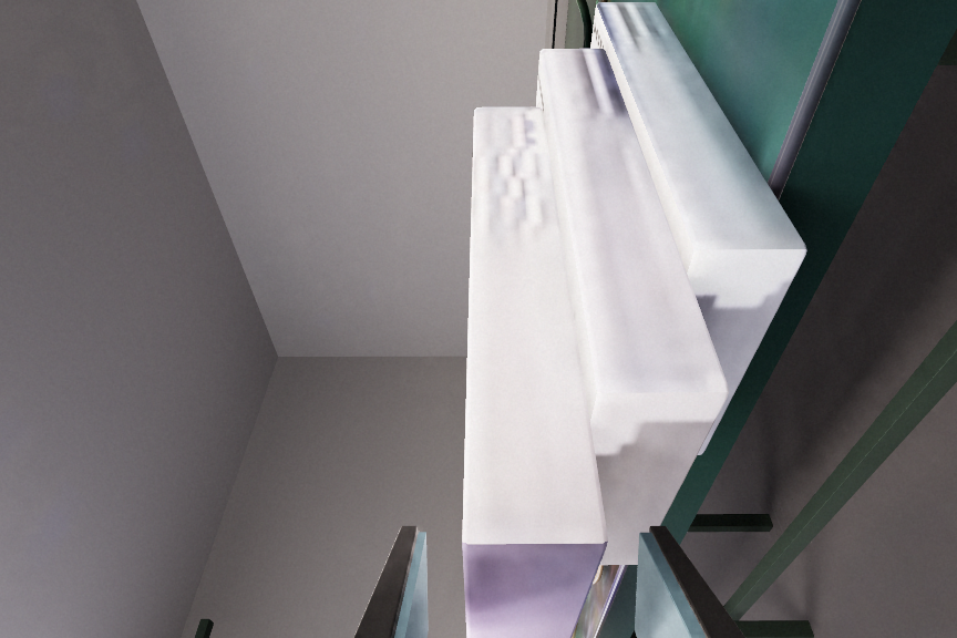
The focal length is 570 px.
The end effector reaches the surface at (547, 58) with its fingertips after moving 15 millimeters right, 164 millimeters up and 135 millimeters forward.
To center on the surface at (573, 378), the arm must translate right.
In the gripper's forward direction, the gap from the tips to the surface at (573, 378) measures 7 millimeters.
